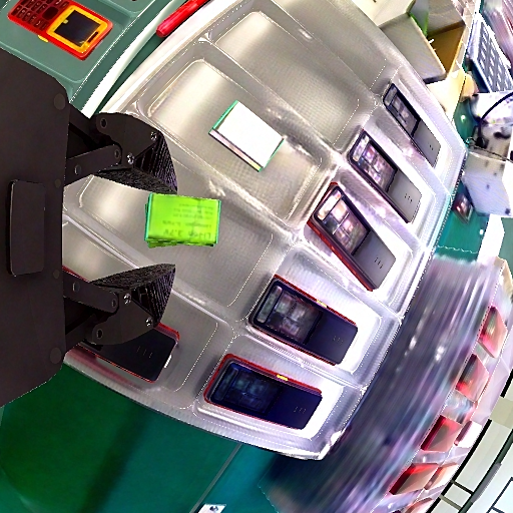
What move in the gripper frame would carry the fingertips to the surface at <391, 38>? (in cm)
right by 21.4 cm / up by 27.2 cm / forward by 17.1 cm

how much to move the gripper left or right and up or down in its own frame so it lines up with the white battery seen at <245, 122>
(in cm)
right by 3.9 cm / up by 9.2 cm

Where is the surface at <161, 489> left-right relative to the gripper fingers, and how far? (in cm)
left by 10.3 cm

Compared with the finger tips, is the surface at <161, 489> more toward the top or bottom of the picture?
bottom

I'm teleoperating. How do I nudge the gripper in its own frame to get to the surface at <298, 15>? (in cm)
right by 8.5 cm / up by 24.1 cm / forward by 9.2 cm

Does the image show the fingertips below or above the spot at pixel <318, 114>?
below

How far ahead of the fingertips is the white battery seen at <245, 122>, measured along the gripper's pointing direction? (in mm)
about 55 mm

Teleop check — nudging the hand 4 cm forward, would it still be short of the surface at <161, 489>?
yes

